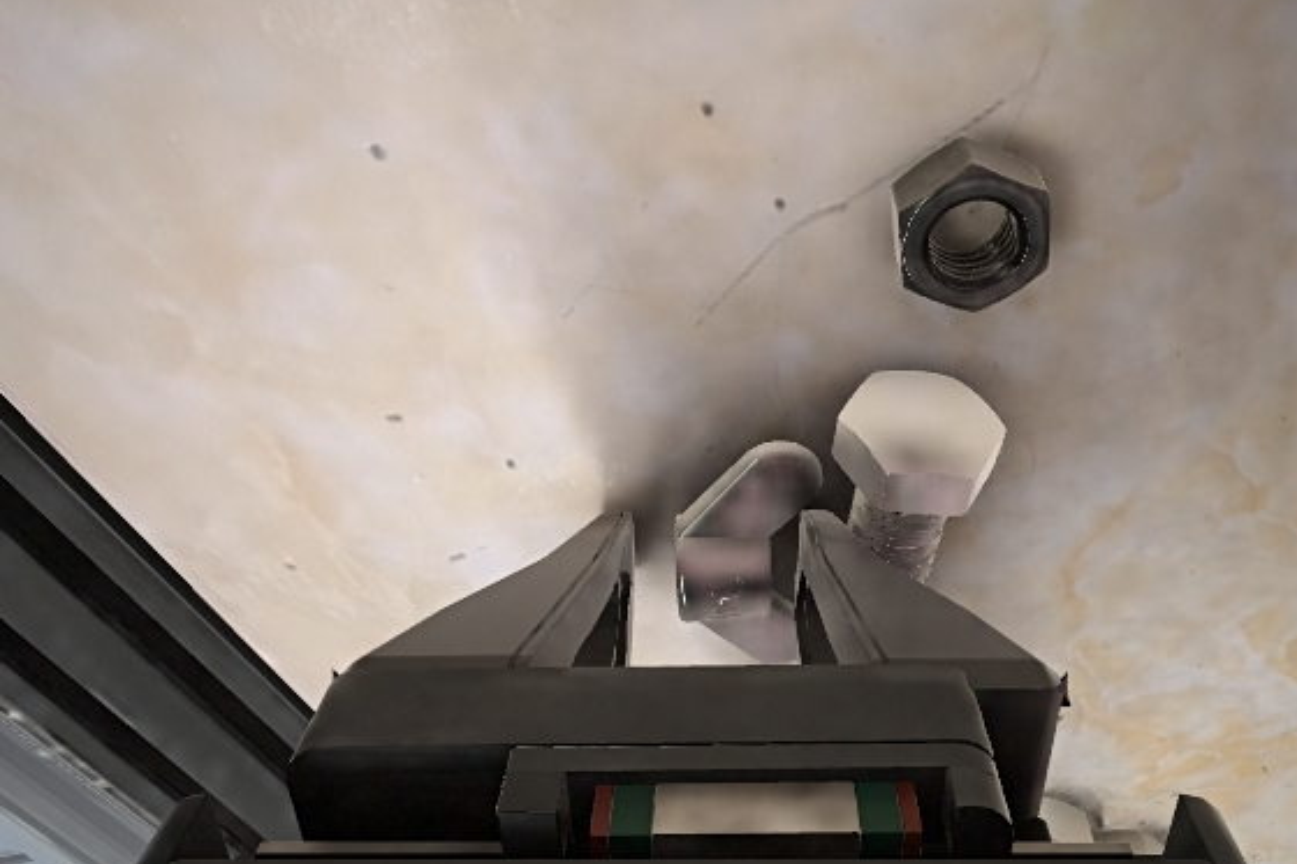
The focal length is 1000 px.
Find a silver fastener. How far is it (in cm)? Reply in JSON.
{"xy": [716, 580], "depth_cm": 17.0}
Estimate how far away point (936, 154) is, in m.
0.14
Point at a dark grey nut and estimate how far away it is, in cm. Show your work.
Location: (971, 274)
Endpoints: (971, 138), (971, 312)
Span in the image = 312 - 138 = 174 px
Physical span ≈ 2.4 cm
Depth = focal length · physical span / span in the image = 1000 · 2.4 / 174 = 13.8 cm
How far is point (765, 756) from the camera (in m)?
0.10
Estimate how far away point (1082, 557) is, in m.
0.19
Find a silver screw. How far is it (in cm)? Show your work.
Location: (895, 427)
Endpoints: (838, 422), (972, 501)
Span in the image = √((972 - 838)² + (501 - 422)²) = 156 px
Physical span ≈ 2.3 cm
Depth = focal length · physical span / span in the image = 1000 · 2.3 / 156 = 14.7 cm
